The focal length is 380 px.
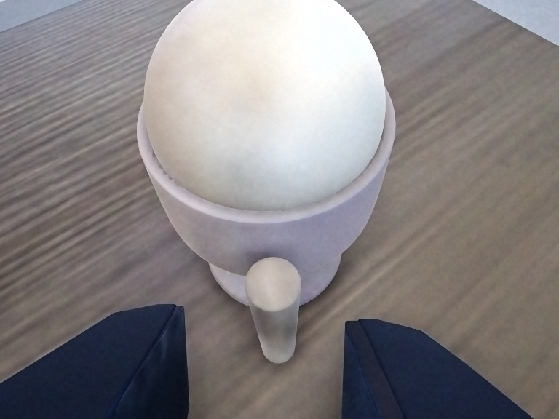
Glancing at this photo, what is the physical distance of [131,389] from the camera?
4.1 centimetres

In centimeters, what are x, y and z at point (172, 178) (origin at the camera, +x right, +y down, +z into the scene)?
(-1.7, -0.5, 6.1)

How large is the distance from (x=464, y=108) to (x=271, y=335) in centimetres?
12.2

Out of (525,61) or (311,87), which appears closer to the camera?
(311,87)

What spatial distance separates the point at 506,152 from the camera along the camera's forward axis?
0.442 feet

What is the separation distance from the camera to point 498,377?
97 millimetres

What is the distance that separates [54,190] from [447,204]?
0.435 ft

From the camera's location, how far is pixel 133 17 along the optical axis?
0.18 meters

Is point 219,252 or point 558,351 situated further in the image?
point 558,351

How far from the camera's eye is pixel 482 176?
5.11 inches

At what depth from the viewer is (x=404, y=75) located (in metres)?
0.16

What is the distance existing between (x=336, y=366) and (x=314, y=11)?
0.08 m

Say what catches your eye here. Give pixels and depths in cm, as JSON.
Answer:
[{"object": "thin wooden peg", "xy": [276, 340], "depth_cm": 7.4}, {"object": "wooden ball", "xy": [272, 116], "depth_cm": 4.8}]

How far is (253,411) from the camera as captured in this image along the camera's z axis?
0.310ft

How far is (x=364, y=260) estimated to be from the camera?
0.12m

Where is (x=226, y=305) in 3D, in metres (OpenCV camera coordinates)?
(-0.015, 0.027, 0.108)
